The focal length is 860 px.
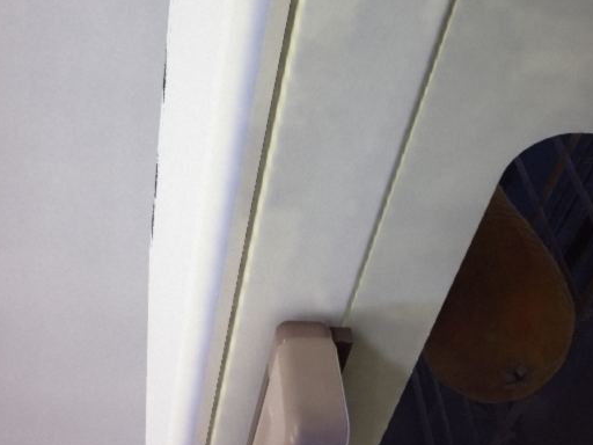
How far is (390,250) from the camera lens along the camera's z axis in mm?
155

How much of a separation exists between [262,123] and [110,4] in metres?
0.455

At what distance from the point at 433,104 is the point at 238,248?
0.142ft

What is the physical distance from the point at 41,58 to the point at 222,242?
0.469 m

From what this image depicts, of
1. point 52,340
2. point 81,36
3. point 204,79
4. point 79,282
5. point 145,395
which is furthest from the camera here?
point 145,395

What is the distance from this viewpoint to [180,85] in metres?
0.247

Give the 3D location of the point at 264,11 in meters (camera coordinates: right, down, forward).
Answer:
(-0.004, -0.029, 0.118)

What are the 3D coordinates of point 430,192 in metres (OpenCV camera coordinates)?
(0.023, -0.005, 0.146)

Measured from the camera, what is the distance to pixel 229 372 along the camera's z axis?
0.177 metres

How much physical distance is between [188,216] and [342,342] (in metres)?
0.047

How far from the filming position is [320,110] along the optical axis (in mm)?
131

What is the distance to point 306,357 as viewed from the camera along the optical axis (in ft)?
0.521

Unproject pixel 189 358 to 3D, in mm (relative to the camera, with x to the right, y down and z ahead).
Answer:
(-22, 28, 176)

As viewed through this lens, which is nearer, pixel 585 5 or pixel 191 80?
pixel 585 5

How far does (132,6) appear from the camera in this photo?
1.827 feet

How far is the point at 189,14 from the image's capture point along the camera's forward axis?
0.221 meters

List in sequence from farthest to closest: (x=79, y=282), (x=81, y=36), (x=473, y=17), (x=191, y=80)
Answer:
(x=79, y=282) > (x=81, y=36) > (x=191, y=80) > (x=473, y=17)

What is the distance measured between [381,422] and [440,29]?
0.105 metres

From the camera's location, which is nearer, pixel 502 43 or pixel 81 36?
pixel 502 43

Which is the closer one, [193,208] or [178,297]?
[193,208]

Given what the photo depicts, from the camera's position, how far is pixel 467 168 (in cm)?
14.3

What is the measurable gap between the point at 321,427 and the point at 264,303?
1.03 inches

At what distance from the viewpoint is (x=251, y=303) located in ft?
0.531
